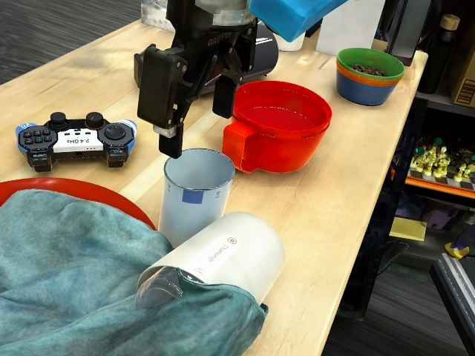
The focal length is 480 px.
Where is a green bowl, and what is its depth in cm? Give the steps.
Pixel: (391, 65)
Edges: (337, 55), (404, 72)
Size in the image = √((404 − 337)² + (72 − 55)²) = 69 px
True size ≈ 11.9 cm
Distance = focal length × true size ÷ size in the image = 480 × 11.9 ÷ 69 = 82.8 cm
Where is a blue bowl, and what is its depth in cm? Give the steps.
Pixel: (364, 96)
Edges: (335, 82), (389, 96)
Size in the image = √((389 − 335)² + (96 − 82)²) = 56 px
True size ≈ 9.7 cm
Distance = focal length × true size ÷ size in the image = 480 × 9.7 ÷ 56 = 83.1 cm
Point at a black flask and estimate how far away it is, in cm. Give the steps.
Pixel: (444, 37)
Edges: (426, 49), (449, 58)
Size in the image = √((449 − 426)² + (58 − 49)²) = 25 px
True size ≈ 7.4 cm
Distance = focal length × true size ÷ size in the image = 480 × 7.4 ÷ 25 = 142.1 cm
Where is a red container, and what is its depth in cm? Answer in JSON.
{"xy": [271, 124], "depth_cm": 68.2}
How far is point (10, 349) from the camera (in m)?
0.373
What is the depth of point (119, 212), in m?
0.518
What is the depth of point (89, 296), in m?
0.446
